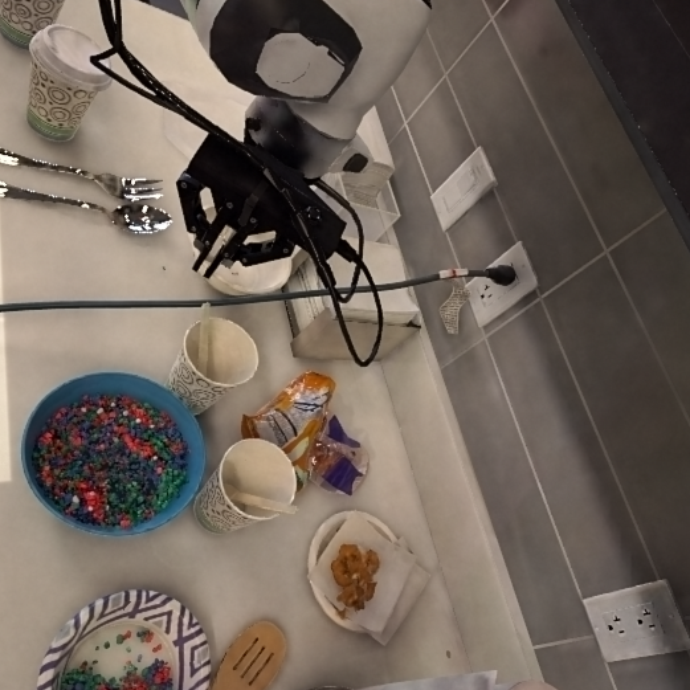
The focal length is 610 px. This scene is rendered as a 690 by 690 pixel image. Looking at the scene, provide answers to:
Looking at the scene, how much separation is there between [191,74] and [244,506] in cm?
76.0

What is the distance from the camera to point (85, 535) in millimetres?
647

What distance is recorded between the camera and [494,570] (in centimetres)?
78.3

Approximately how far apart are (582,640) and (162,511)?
50.5 centimetres

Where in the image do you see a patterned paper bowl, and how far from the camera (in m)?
(183, 635), 0.622 m

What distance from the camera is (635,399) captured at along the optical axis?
0.66 metres

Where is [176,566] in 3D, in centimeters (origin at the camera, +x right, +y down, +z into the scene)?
(-18.2, 24.2, 67.8)

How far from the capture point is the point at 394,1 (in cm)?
44.9

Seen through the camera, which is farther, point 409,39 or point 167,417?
point 167,417

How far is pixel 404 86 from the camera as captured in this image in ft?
3.34

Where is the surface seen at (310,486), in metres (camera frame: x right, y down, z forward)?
(-0.044, 0.190, 0.816)

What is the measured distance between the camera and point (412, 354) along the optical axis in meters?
0.94

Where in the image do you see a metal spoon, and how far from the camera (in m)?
[121, 216], 0.865 m

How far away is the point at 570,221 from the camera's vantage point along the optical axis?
741mm

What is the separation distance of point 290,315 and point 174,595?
1.392ft

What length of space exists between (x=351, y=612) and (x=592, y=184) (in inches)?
23.47

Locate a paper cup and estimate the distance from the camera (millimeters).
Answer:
(44, 113), 827 millimeters

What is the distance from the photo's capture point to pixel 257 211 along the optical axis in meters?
0.51

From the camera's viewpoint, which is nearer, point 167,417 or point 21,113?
point 167,417

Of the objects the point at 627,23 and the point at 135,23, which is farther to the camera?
the point at 135,23
